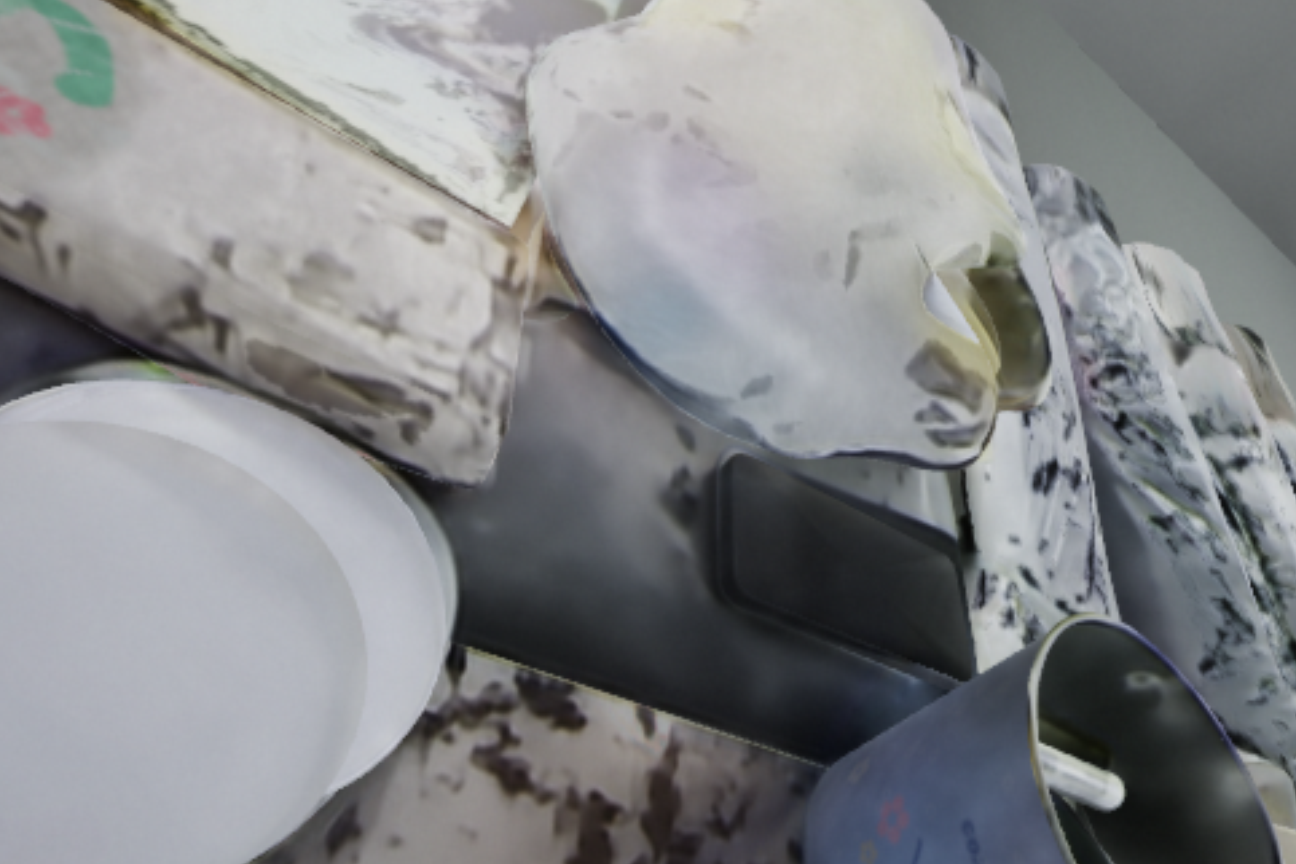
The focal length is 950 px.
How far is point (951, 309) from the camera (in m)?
0.423
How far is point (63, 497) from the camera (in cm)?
25.8
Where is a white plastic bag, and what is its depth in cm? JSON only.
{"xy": [741, 162], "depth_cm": 44.3}
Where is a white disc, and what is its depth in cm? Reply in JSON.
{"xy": [116, 707], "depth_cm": 24.4}
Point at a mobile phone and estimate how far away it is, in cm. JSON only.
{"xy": [886, 613], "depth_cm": 47.5}
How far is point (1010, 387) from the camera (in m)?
0.568
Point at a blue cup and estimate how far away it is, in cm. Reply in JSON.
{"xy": [935, 822], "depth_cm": 35.1}
